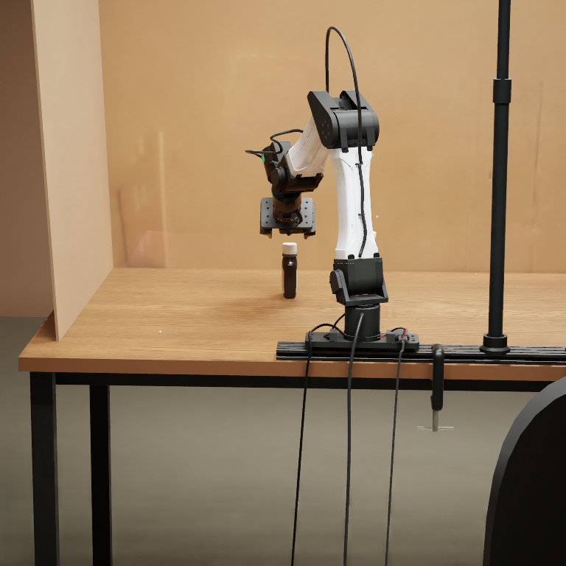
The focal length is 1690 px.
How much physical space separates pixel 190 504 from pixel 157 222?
99.0cm

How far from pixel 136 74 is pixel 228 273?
0.478 metres

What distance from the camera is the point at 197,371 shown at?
2.980m

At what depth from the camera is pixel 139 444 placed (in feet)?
16.218

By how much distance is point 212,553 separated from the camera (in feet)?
13.444

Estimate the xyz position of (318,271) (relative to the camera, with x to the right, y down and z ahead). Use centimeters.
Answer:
(7.7, -2.5, 373.9)

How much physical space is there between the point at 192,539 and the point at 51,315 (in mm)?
1076

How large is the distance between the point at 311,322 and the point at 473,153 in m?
0.675

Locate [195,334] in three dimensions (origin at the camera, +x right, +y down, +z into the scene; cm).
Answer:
(-16.3, 9.7, 315.9)

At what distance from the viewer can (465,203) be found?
3.720 meters

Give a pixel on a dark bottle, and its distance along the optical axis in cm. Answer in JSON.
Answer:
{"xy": [289, 293], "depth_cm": 345.5}

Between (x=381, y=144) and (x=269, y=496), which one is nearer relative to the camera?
(x=381, y=144)

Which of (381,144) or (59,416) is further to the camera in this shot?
(59,416)

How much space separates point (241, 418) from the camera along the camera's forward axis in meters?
5.213

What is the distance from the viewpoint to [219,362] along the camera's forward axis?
297.5 cm

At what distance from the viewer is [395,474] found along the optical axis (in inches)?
184.72

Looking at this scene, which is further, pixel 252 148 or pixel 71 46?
pixel 252 148

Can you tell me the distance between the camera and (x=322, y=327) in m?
3.222
